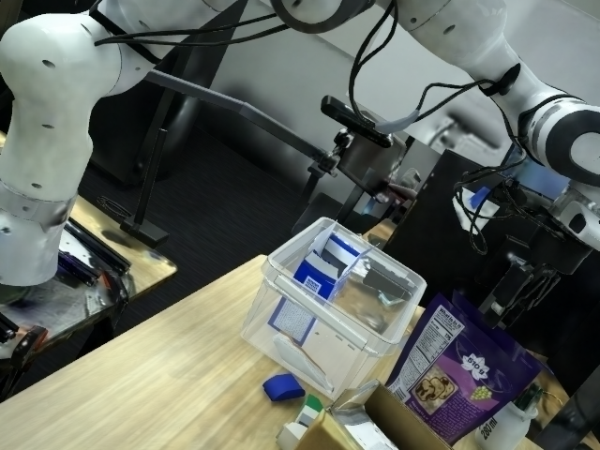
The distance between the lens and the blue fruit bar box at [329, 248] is 121.0cm.
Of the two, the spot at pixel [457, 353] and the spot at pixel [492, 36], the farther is the spot at pixel [457, 353].
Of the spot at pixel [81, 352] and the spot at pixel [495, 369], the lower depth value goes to the spot at pixel [495, 369].
